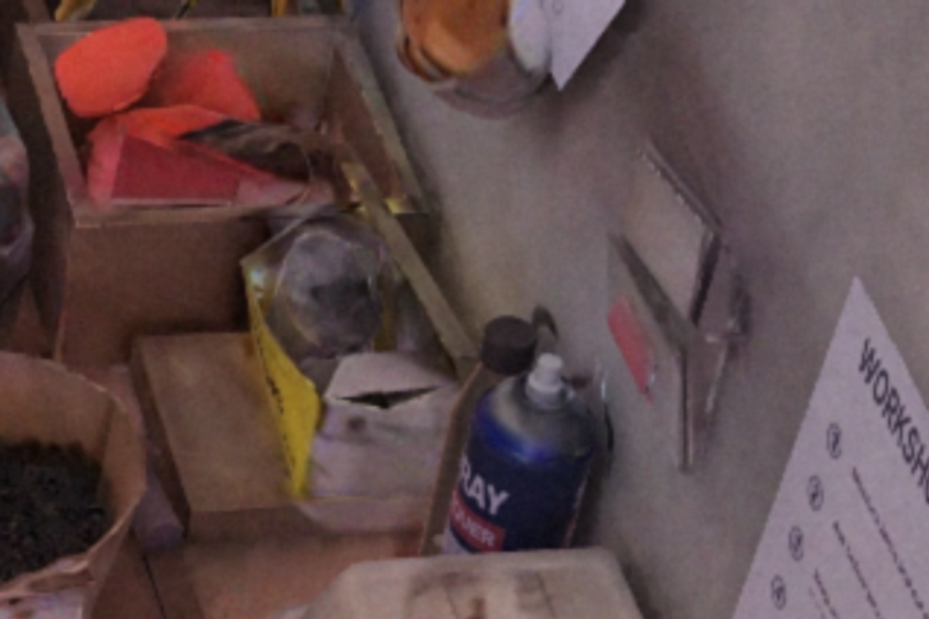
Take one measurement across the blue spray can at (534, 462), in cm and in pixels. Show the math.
Actual size ~ 6.4 cm
Endpoints: (464, 446), (586, 474)
Size in the image = sqrt((586 - 464)**2 + (474 - 446)**2) = 125 px
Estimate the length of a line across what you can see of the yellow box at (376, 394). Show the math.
Actual size ~ 16.8 cm
Endpoints: (331, 213), (401, 493)
Size in the image = sqrt((401 - 331)**2 + (493 - 213)**2) = 289 px
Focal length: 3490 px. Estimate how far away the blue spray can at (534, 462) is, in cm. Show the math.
Distance = focal length * actual size / size in the image = 3490 * 6.4 / 125 = 178.7 cm
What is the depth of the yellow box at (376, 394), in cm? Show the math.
Distance = focal length * actual size / size in the image = 3490 * 16.8 / 289 = 202.9 cm
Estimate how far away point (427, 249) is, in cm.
202.2
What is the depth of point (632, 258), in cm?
172.6
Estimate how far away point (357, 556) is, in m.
1.93
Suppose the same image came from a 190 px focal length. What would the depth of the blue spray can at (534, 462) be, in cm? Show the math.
Distance = focal length * actual size / size in the image = 190 * 6.4 / 125 = 9.7 cm
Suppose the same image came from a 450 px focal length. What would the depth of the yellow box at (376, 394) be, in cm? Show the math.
Distance = focal length * actual size / size in the image = 450 * 16.8 / 289 = 26.2 cm
